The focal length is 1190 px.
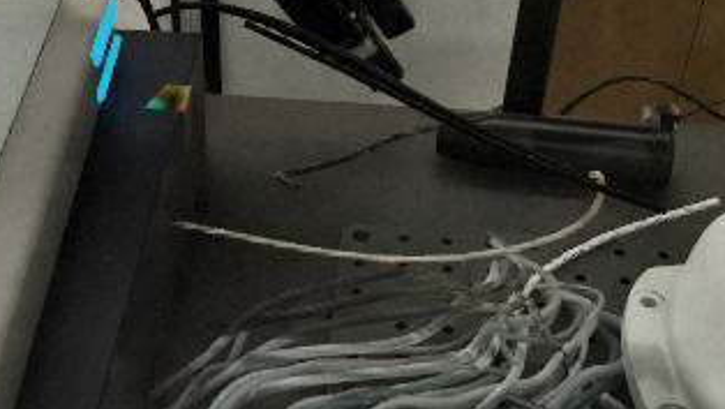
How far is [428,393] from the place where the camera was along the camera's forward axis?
0.595 metres

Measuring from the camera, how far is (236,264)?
0.706 m

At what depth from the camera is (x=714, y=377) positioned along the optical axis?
0.538m

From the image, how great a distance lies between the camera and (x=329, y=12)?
0.669 meters

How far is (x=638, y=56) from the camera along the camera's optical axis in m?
2.113

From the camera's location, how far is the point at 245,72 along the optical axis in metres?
1.875

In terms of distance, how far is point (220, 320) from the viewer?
667 mm

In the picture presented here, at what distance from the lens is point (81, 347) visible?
51.2 centimetres

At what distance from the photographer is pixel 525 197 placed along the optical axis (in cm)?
77.3

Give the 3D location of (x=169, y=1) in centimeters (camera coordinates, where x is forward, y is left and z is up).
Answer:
(178.3, 29.3, 30.9)

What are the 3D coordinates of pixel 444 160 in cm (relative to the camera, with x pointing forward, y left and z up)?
(80.3, -5.5, 3.0)

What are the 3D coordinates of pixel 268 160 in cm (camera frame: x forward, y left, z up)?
(79.5, 6.3, 3.0)

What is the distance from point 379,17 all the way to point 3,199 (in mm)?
324
